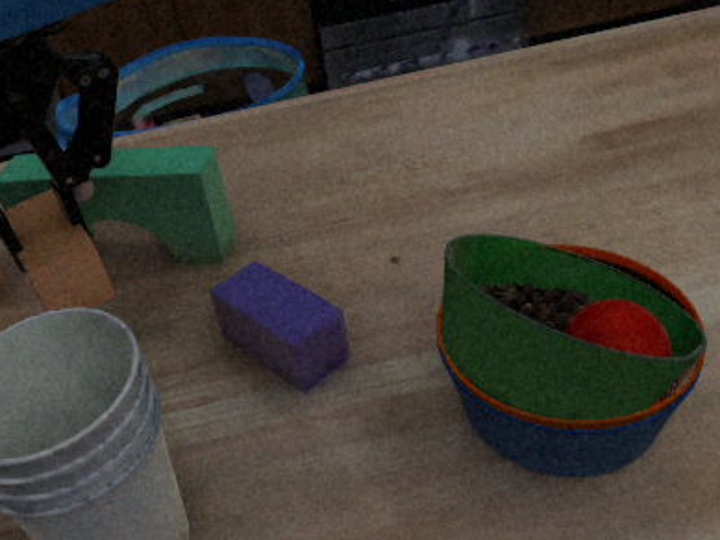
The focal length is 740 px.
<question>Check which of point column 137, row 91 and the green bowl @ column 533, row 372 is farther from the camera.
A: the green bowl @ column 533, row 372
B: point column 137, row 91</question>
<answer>B</answer>
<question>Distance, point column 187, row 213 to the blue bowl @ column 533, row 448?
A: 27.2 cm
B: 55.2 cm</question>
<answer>A</answer>
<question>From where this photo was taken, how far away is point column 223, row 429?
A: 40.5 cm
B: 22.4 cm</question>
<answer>A</answer>
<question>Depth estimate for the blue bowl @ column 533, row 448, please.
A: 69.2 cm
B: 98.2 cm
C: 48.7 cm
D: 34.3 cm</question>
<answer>D</answer>
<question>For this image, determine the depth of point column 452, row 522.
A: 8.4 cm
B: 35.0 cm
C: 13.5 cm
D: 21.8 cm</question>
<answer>B</answer>
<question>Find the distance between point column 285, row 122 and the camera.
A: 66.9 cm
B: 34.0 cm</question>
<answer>A</answer>
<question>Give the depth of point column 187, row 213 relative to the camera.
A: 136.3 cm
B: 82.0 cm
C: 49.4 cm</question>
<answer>C</answer>
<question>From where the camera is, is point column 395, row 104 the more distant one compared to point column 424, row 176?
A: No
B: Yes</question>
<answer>B</answer>
